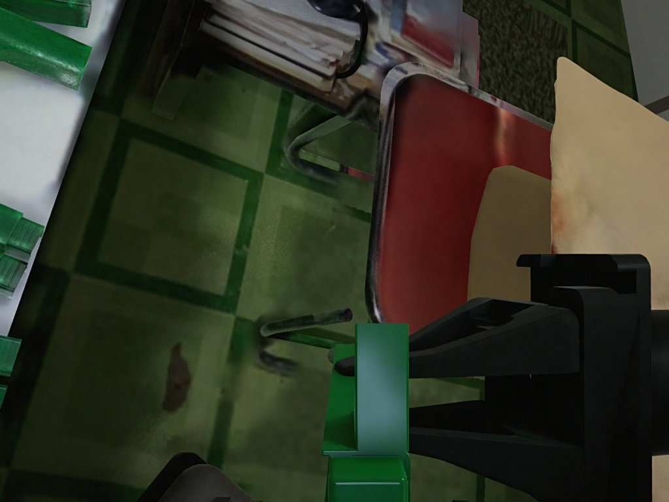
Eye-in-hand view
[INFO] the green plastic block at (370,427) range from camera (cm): 13.0
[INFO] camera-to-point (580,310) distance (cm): 20.0
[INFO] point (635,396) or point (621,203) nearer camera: point (635,396)
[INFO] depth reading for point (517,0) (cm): 133.2
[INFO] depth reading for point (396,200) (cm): 77.4
